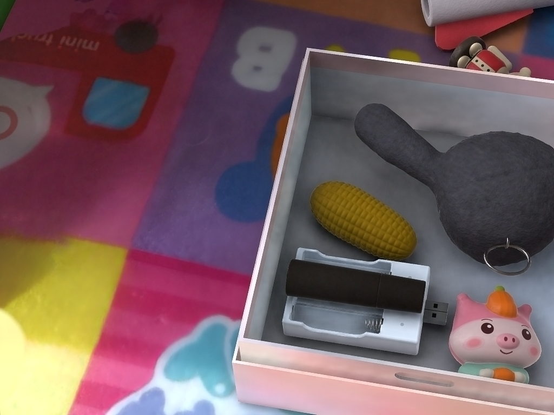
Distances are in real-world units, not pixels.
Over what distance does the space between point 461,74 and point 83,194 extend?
0.777 feet

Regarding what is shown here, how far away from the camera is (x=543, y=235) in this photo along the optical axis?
733 mm

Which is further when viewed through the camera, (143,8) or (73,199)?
(143,8)

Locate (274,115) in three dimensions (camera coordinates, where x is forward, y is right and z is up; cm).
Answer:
(84.3, -0.2, 5.7)

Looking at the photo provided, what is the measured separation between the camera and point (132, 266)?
2.590ft

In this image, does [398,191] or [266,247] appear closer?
[266,247]

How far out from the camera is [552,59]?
0.859 m

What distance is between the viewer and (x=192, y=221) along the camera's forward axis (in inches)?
31.65

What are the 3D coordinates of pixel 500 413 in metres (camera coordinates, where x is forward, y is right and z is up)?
(0.690, 0.114, -0.105)

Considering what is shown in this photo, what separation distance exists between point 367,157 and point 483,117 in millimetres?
73

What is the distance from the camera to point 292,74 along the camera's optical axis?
85.8 centimetres

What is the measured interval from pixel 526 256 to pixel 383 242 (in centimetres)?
7.9

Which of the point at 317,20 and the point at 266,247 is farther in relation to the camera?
the point at 317,20

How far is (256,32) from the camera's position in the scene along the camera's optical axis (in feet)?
2.877

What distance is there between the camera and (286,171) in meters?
0.760

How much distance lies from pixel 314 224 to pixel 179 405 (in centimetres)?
13.4

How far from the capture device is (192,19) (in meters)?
0.885
